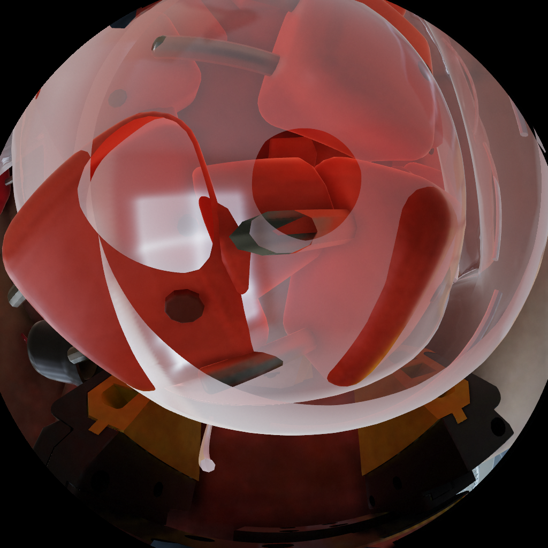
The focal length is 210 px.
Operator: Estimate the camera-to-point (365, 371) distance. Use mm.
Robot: 26 mm.
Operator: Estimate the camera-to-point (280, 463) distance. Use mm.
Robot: 67 mm.
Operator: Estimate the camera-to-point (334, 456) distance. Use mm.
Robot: 71 mm.
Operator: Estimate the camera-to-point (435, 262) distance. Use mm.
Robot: 16 mm.
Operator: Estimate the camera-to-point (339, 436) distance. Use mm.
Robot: 81 mm.
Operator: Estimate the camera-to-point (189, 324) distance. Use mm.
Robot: 20 mm.
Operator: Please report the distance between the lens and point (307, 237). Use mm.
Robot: 21 mm.
